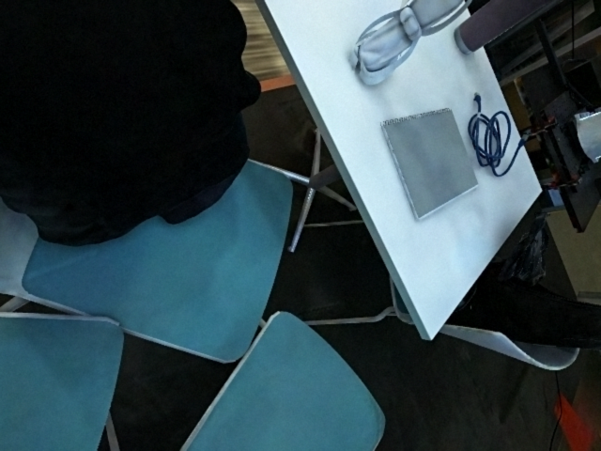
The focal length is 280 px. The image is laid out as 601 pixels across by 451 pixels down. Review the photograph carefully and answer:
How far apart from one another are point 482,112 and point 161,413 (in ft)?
4.438

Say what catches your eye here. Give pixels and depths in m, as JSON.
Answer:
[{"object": "notebook", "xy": [436, 145], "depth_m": 0.638}, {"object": "dark purple water bottle", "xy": [473, 32], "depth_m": 0.740}, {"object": "blue coiled cable", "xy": [499, 144], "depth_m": 0.784}]

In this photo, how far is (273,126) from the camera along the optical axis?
1288mm

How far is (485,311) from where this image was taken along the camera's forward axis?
68.2 centimetres

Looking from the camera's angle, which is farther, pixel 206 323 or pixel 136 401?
pixel 136 401

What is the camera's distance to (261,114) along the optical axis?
1265mm

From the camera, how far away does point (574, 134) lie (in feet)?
3.171

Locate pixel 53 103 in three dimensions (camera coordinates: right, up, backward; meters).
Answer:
(-0.239, 0.118, -0.269)

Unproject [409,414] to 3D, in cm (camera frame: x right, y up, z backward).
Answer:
(56.2, -97.3, -142.8)

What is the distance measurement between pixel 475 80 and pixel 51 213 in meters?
1.037

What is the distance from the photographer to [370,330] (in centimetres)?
138.5

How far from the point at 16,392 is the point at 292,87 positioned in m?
1.394

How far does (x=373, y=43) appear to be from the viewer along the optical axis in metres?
0.515

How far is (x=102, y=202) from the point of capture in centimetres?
41.2

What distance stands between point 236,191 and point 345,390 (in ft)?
1.905

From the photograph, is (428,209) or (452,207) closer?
(428,209)

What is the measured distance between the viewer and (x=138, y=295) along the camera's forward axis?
53.4cm

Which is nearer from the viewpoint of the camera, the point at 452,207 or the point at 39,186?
the point at 39,186
